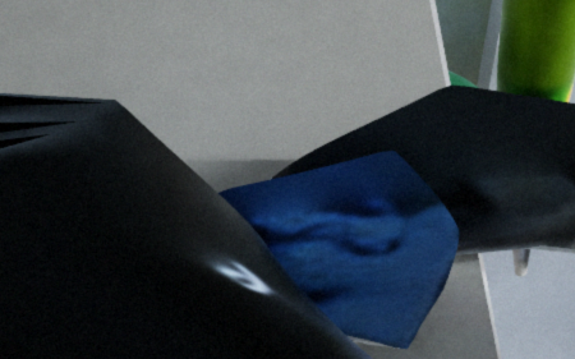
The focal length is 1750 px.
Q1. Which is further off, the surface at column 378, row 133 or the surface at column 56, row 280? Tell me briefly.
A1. Farther: the surface at column 378, row 133

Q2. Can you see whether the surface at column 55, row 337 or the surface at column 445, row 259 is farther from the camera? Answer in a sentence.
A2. The surface at column 445, row 259 is further.

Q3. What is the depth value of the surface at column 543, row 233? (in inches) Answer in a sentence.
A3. That's 35.9 inches.

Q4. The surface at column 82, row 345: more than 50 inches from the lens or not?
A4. no

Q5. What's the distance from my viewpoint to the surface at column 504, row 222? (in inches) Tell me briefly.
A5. Looks like 35.0 inches.

